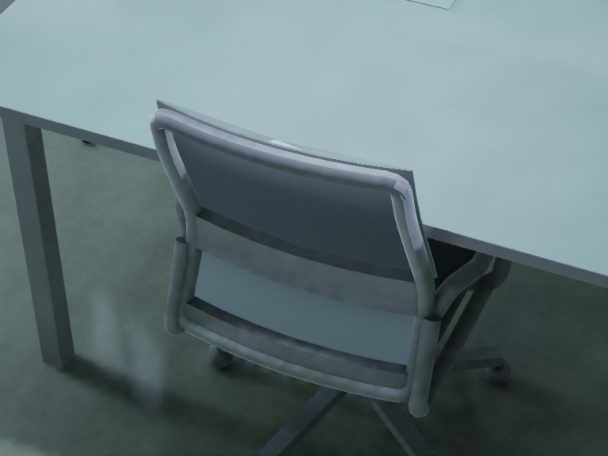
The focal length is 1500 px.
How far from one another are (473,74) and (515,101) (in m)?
0.104

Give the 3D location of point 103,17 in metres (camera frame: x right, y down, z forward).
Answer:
(-0.366, -0.385, 2.744)

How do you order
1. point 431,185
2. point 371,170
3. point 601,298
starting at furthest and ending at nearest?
point 601,298 → point 431,185 → point 371,170

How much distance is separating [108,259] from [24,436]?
0.532 meters

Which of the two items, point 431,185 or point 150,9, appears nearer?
point 431,185

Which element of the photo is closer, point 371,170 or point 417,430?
point 371,170

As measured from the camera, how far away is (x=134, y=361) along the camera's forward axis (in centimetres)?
313.3

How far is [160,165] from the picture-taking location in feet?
11.876

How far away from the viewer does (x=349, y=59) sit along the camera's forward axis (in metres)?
2.640

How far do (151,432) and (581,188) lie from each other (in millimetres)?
1070

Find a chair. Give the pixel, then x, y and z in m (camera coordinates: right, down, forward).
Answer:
(362,272), at (0.095, 0.072, 2.426)

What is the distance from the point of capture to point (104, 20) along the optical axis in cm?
273.6

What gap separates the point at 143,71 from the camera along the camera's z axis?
2.615 metres

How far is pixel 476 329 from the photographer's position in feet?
10.497

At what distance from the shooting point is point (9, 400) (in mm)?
3053

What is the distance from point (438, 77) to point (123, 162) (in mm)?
1230

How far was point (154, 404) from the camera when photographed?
3.044 metres

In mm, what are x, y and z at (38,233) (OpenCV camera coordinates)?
(-507, 10, 2870)
